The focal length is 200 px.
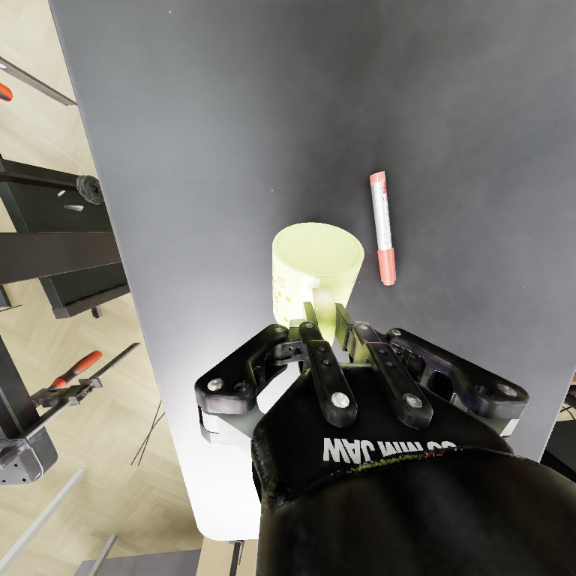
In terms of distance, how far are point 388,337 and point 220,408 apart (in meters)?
0.10

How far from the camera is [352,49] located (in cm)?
21.5

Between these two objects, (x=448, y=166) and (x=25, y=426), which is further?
(x=25, y=426)

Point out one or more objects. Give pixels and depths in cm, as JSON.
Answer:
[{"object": "marker", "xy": [378, 208], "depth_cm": 24.5}]

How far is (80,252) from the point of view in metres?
0.44

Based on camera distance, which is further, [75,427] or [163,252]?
[75,427]

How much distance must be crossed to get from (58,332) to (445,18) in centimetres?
174.8

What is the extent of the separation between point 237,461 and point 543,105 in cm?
67.9

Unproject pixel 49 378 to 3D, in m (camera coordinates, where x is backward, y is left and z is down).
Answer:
(-1.175, 1.394, 0.527)

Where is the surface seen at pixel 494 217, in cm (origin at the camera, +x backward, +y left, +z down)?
(-26.5, -27.2, -9.3)

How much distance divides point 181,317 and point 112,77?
0.933 feet

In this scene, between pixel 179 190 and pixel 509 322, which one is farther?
pixel 509 322

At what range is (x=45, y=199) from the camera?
1.763 feet

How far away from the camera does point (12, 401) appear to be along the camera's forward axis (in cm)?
28.0

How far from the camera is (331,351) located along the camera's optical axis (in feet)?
0.30

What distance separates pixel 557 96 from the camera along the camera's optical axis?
23.0cm

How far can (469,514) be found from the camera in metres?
0.03

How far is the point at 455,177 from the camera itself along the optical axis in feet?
0.82
